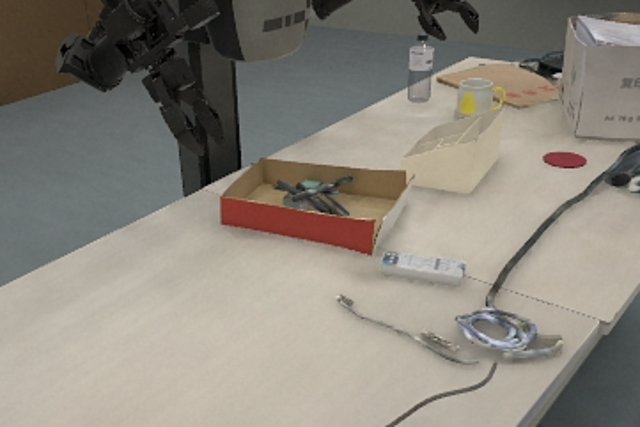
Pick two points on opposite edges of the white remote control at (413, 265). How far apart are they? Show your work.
True size ≈ 13.8 cm
Edge pixels: (381, 260), (464, 274)
Size in the image = √((464 − 381)² + (274 − 260)²) = 84 px
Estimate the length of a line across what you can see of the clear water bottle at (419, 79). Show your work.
True size ≈ 17.3 cm
Edge pixels: (418, 102), (422, 40)
Size in the image = √((422 − 418)² + (102 − 40)²) = 62 px
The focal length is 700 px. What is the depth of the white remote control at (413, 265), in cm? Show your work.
Depth = focal length × true size / size in the image = 700 × 13.8 / 84 = 115.0 cm
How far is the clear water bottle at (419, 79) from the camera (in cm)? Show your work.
Depth = focal length × true size / size in the image = 700 × 17.3 / 62 = 195.3 cm
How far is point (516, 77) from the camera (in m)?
2.134
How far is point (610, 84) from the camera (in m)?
1.632
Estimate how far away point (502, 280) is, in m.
1.168
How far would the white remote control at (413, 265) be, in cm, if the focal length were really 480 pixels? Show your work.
Depth = focal length × true size / size in the image = 480 × 13.8 / 84 = 78.9 cm
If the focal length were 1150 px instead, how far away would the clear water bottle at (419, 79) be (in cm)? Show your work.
Depth = focal length × true size / size in the image = 1150 × 17.3 / 62 = 320.9 cm
